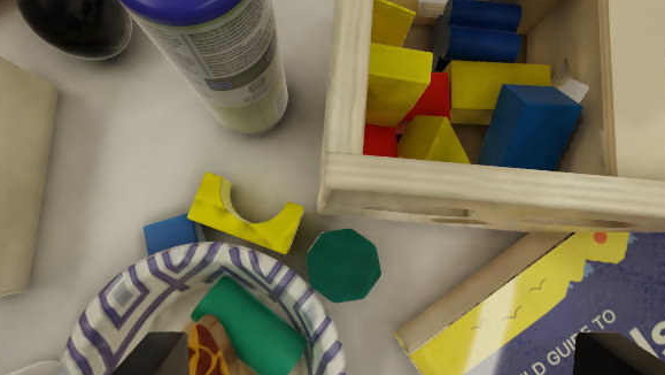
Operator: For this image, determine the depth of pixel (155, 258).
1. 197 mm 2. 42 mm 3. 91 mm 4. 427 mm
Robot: 1.
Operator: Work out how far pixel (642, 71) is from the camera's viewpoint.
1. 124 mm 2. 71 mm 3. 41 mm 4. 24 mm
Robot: 1.
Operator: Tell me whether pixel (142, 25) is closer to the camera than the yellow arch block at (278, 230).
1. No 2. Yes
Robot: 2.
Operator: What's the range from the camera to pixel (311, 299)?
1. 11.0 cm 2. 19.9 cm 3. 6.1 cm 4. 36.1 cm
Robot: 2.
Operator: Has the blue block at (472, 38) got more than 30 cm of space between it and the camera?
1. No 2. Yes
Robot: 1.
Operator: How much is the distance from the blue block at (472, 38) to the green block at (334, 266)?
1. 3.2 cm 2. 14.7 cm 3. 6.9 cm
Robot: 2.
